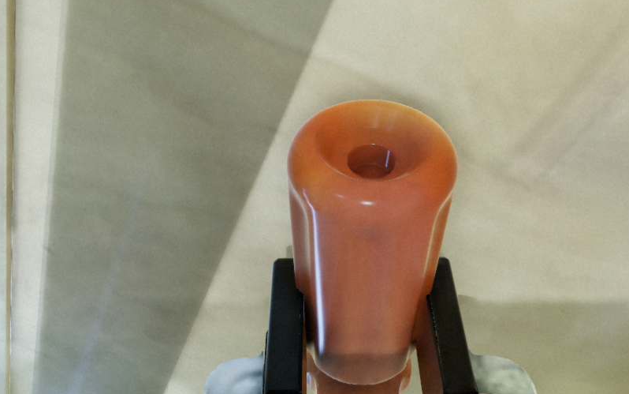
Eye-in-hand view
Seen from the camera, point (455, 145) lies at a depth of 13 cm.
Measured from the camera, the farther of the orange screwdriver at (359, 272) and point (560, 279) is point (560, 279).
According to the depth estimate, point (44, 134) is 13 cm from the camera.
